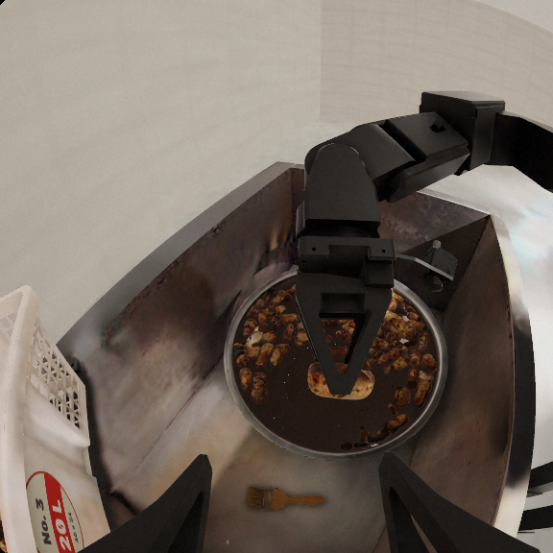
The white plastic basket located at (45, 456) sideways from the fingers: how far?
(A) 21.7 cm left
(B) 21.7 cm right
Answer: (A)
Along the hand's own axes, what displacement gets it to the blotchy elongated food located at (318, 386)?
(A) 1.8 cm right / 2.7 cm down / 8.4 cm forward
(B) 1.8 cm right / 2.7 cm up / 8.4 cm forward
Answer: (A)
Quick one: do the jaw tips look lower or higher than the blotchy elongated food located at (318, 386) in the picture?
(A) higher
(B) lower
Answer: (B)
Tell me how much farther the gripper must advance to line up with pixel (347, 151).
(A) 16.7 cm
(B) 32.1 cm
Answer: (A)
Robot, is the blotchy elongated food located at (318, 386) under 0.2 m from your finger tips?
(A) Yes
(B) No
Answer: (A)
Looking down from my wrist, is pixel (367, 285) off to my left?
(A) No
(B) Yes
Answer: (A)
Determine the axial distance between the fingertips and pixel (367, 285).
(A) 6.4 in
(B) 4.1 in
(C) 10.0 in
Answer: (B)
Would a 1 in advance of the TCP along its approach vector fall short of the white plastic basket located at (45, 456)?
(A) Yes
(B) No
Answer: (B)
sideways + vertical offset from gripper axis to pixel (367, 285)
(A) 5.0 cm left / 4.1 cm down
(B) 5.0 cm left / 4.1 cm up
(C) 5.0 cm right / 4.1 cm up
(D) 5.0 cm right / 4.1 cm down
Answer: (C)
